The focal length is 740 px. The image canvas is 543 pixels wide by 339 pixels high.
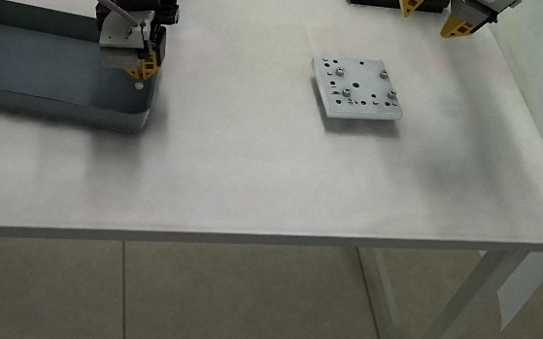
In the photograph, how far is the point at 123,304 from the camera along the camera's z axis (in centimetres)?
167.9

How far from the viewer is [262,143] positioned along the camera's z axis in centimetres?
106.0

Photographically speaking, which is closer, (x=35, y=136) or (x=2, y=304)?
(x=35, y=136)

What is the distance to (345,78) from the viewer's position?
113.3 cm

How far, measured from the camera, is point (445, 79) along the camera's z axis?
49.38 inches

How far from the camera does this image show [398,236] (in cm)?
100.1

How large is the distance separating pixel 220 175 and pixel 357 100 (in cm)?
24.7

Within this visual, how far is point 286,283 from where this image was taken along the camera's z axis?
1814mm

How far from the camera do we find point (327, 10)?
4.298 feet

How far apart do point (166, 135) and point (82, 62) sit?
179 millimetres

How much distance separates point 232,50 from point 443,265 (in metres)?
1.037

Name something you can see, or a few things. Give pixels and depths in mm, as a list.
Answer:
- grey metal mounting plate (356, 85): 1135 mm

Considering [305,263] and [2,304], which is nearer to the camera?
[2,304]

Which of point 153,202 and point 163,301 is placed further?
point 163,301

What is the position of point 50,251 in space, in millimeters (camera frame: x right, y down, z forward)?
(-517, 190, 1728)

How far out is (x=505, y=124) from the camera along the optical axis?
121.0 centimetres

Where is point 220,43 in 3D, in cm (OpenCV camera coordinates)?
(-8.2, -20.2, 118.5)

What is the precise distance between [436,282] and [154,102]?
43.76 inches
